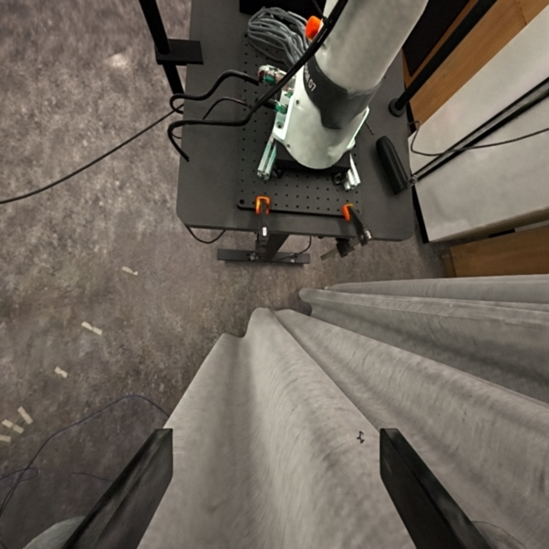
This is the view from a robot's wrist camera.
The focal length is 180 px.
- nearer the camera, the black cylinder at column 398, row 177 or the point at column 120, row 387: The black cylinder at column 398, row 177
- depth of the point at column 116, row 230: 116.1 centimeters
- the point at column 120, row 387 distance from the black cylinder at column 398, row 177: 164.3 centimeters
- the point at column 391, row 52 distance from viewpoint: 22.2 centimeters
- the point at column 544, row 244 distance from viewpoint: 95.7 centimeters
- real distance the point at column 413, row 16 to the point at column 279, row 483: 51.9 centimeters
